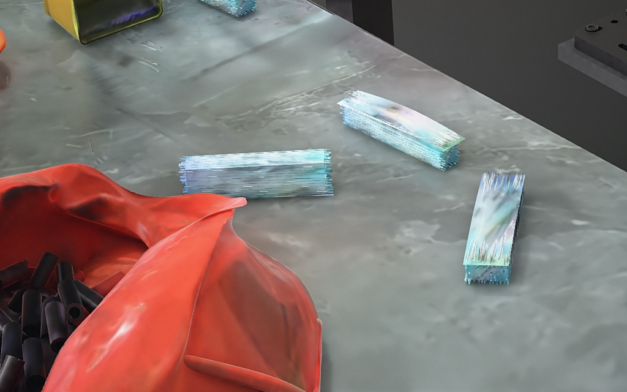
<question>The spot at [76, 373] from the spot at [480, 241], distance? Measure in cm.</question>
<answer>roughly 30.0 cm</answer>
<question>Is the separation between the short black tube at [32, 362] and the camera under 38 cm? Yes or no?</question>
<answer>no</answer>
<question>So how far away from us is the spot at [593, 213] in this picture? Measure in cm.</question>
<answer>roughly 110.9 cm</answer>
